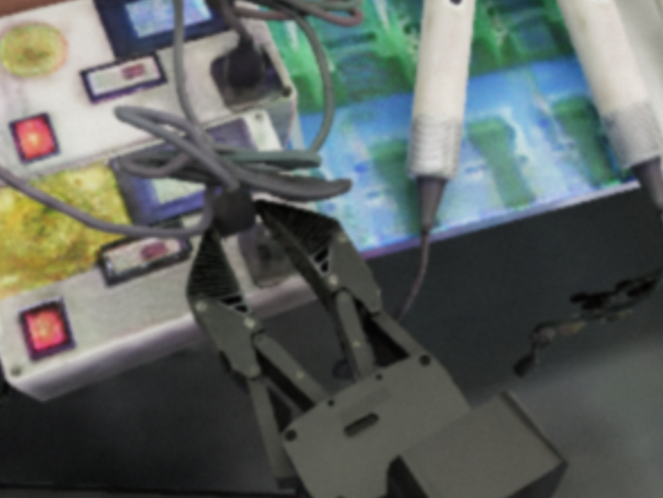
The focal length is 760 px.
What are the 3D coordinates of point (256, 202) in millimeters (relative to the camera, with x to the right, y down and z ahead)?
(-40, -25, 409)

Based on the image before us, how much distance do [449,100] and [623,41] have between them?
0.490 ft

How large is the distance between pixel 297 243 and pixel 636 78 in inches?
13.35

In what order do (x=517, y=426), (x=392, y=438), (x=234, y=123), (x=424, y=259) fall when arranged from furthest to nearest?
(x=424, y=259) > (x=234, y=123) > (x=392, y=438) > (x=517, y=426)

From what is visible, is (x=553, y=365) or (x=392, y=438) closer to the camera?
(x=392, y=438)

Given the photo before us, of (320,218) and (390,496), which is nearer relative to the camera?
(390,496)

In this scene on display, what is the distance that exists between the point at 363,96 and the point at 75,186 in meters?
0.244

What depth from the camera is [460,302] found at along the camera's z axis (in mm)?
1444

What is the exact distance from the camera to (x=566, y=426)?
1385 millimetres

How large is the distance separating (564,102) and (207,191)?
1.165 feet

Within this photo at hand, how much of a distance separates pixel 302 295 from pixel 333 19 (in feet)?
0.591

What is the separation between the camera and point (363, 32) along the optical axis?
0.626 m

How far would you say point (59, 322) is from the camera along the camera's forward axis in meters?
0.432

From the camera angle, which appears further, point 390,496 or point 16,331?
point 16,331

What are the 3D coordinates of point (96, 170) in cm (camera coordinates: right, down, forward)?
(-14.7, -4.9, 47.2)

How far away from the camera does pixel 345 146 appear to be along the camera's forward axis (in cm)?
58.6

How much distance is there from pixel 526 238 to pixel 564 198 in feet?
3.076

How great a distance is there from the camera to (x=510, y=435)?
0.223 metres

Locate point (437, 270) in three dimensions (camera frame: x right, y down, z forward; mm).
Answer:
(205, 41, 1461)

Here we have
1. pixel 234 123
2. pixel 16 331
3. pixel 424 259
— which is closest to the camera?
pixel 16 331

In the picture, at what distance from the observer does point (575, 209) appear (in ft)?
5.076

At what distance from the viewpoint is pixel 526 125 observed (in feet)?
2.013

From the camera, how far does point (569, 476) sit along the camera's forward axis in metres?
1.354
